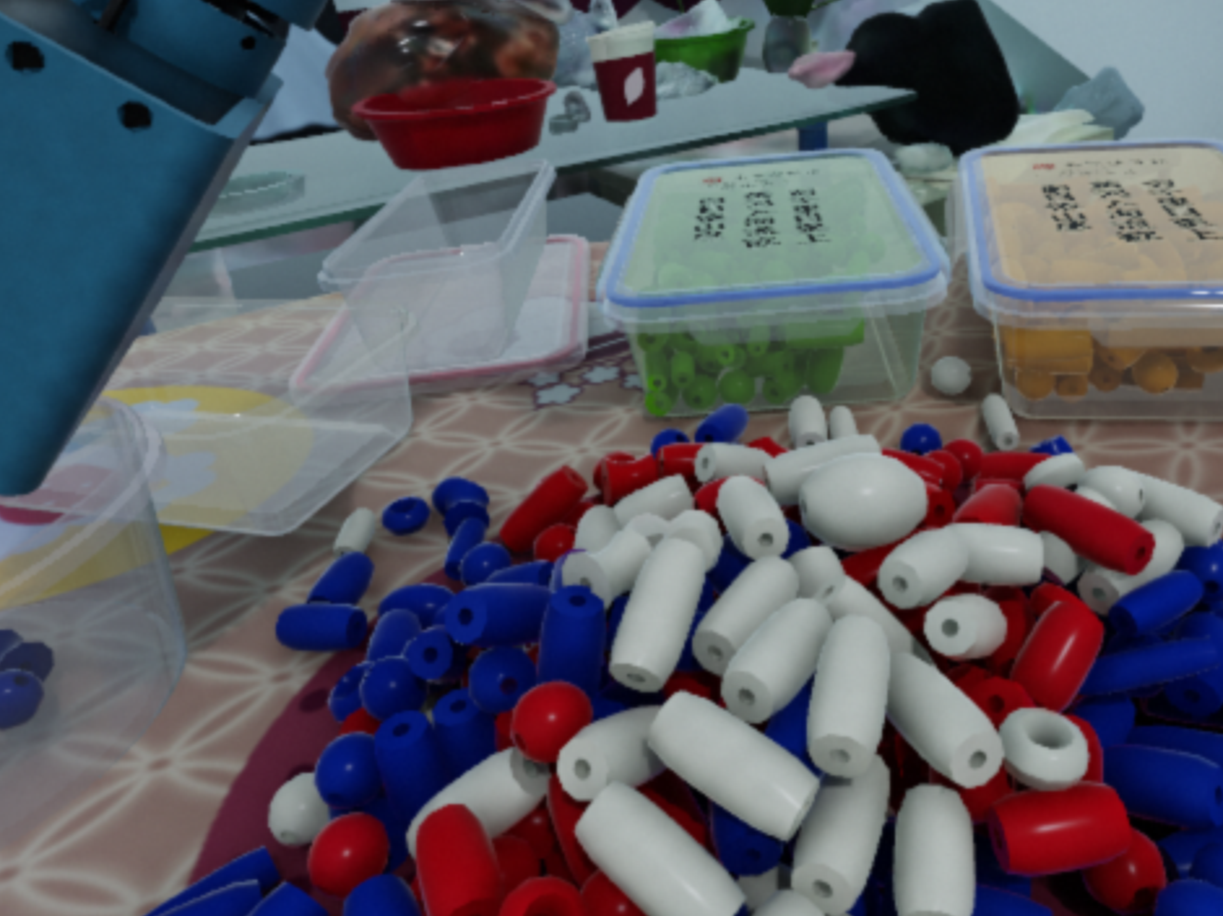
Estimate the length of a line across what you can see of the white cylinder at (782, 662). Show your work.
True size ~ 1.4 cm
Edge pixels: (752, 636), (805, 683)
Apparent size = sqrt((805 - 752)**2 + (683 - 636)**2) = 71 px
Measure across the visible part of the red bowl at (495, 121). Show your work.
True size ~ 15.1 cm
Edge pixels: (377, 136), (546, 112)
Apparent size = sqrt((546 - 377)**2 + (136 - 112)**2) = 171 px
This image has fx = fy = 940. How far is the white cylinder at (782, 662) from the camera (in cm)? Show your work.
Distance from the camera = focal length * true size / apparent size = 940 * 1.4 / 71 = 18.5 cm
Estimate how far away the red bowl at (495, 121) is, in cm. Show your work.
Distance from the camera = focal length * true size / apparent size = 940 * 15.1 / 171 = 83.0 cm
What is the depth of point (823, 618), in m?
0.206
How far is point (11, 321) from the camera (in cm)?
17.0
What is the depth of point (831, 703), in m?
0.178
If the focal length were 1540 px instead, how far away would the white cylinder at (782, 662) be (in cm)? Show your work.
Distance from the camera = focal length * true size / apparent size = 1540 * 1.4 / 71 = 30.4 cm
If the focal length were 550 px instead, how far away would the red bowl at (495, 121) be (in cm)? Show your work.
Distance from the camera = focal length * true size / apparent size = 550 * 15.1 / 171 = 48.6 cm
